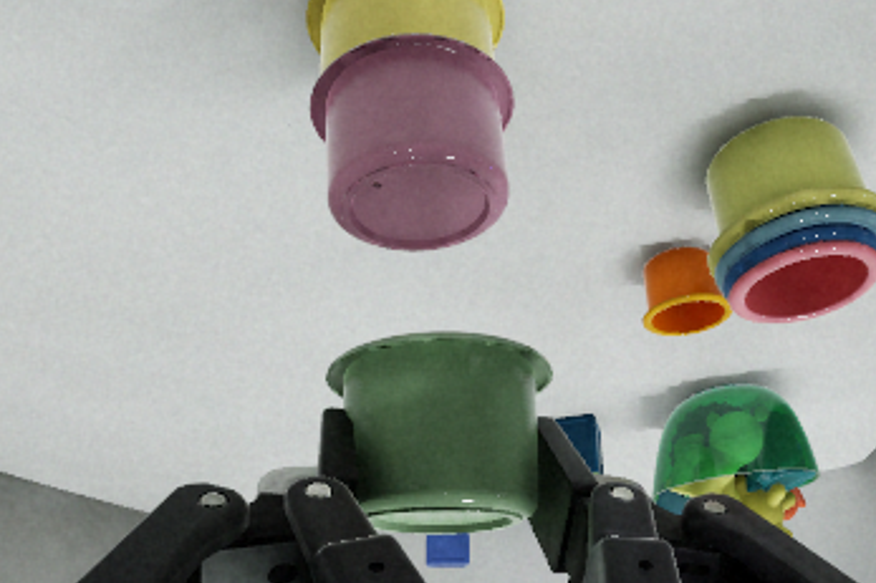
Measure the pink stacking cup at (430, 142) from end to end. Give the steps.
True span ≈ 4.8 cm
Endpoints: (323, 142), (504, 142)
Apparent span = 504 − 323 = 181 px
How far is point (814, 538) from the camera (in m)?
0.850
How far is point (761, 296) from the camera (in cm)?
27.0
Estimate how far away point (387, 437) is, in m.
0.145
